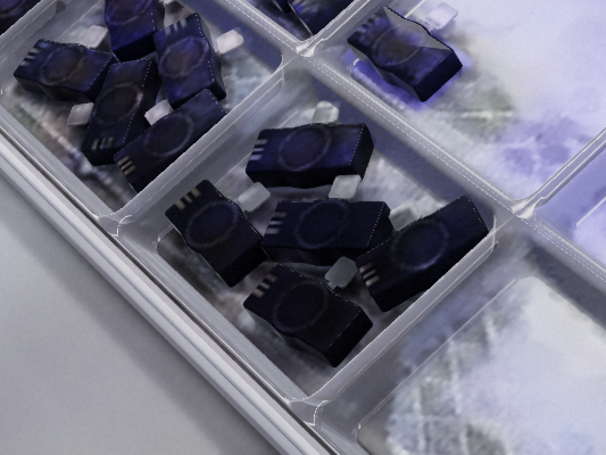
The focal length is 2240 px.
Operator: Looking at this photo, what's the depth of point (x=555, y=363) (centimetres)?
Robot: It's 51.7 cm away.
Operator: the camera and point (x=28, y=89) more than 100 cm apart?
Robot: nope
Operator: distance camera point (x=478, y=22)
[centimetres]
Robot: Roughly 60.1 cm from the viewpoint.
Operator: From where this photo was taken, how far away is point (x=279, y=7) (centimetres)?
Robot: Looks like 63.8 cm.
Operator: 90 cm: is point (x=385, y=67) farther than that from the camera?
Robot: nope
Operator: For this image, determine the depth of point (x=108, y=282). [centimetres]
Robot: Its depth is about 62.6 cm.
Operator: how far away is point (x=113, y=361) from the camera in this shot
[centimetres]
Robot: Roughly 60.6 cm.
